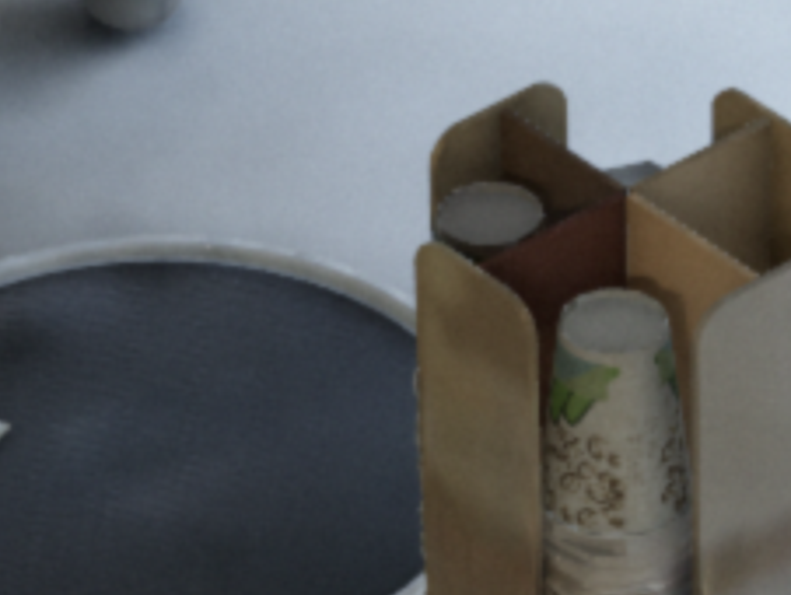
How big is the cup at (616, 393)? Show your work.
True span: about 13.6 cm
Edge pixels: (616, 287), (616, 541)
Span in the image = 541 - 287 = 254 px
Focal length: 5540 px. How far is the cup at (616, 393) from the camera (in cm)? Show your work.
Depth = focal length * true span / span in the image = 5540 * 13.6 / 254 = 296.6 cm
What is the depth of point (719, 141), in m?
3.000
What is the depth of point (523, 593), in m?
3.009
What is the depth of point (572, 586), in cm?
298.8
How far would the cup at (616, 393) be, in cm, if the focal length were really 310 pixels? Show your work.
Depth = focal length * true span / span in the image = 310 * 13.6 / 254 = 16.6 cm
